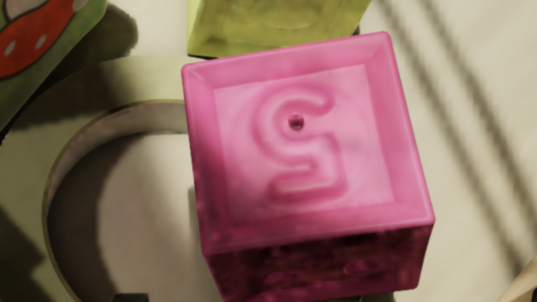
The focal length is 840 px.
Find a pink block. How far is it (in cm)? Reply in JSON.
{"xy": [323, 203], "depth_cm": 19.5}
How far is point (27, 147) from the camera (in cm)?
24.7
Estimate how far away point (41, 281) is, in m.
0.228
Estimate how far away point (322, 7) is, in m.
0.272
